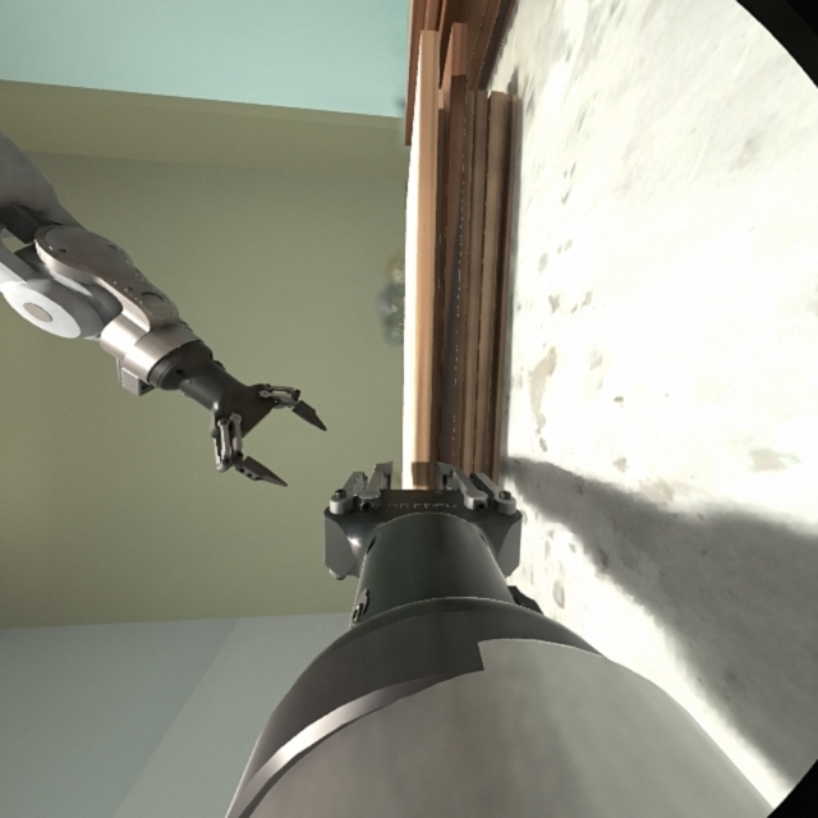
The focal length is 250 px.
tool tip to point x=449, y=329: 131 mm
point x=10, y=197 distance along gripper axis: 7 mm
side offset from the fingertips to point x=10, y=197: 344 mm left
point x=497, y=358 from gripper fingertips: 143 mm
